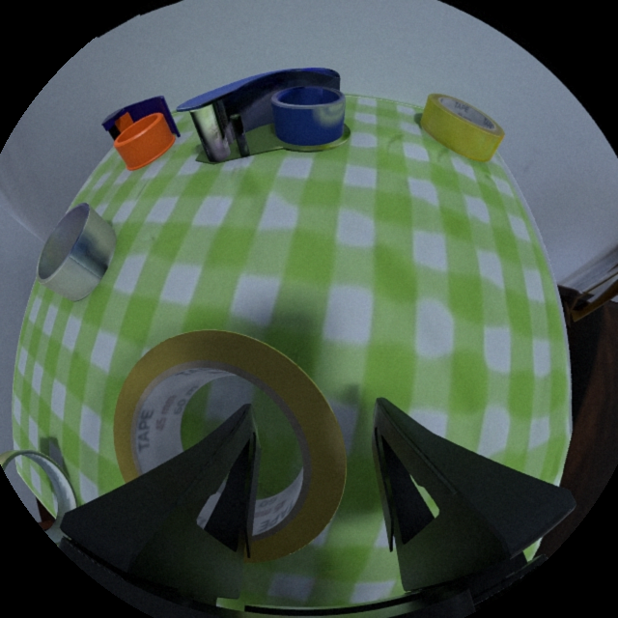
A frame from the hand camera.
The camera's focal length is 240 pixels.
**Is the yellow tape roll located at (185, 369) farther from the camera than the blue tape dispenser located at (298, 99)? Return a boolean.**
false

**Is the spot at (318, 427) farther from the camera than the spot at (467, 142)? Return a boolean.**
false

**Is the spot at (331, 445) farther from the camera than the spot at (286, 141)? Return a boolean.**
false

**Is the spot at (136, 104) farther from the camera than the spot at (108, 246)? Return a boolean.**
true

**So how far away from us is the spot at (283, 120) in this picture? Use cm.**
About 16.9 cm.

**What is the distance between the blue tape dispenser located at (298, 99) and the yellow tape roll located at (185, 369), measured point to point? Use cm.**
~27.2 cm

